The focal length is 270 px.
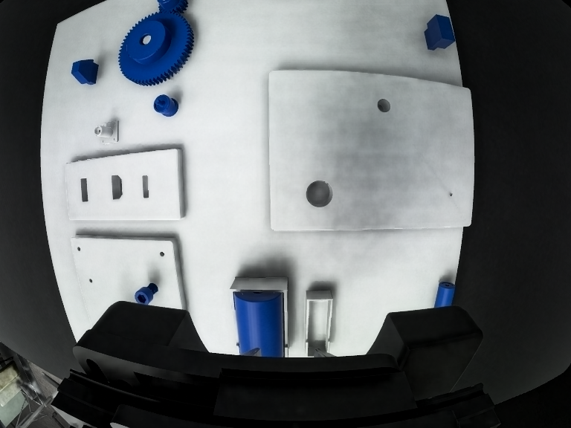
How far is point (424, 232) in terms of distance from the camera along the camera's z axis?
0.598 feet

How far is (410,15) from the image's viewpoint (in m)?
0.15

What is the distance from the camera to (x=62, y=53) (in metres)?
0.16

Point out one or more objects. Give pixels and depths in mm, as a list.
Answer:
- thin blue cylinder (448,292): 175 mm

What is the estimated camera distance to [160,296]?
187 millimetres

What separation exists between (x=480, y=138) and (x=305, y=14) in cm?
17.2

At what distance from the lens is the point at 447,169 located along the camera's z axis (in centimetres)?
16.1

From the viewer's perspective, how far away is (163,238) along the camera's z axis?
185 millimetres

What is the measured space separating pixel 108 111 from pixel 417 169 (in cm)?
23.9

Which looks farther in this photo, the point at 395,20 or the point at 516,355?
the point at 516,355

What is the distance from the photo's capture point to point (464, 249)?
190 mm

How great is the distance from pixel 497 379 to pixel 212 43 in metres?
0.48

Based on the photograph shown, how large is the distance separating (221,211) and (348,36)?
158 millimetres

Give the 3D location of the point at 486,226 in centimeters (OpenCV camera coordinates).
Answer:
(17.7, 1.1, 18.7)

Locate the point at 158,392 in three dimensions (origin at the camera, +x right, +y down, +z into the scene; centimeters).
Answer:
(-2.5, 3.5, 3.9)

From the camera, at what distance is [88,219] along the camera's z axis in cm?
17.9

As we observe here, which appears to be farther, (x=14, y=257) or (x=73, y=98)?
(x=14, y=257)
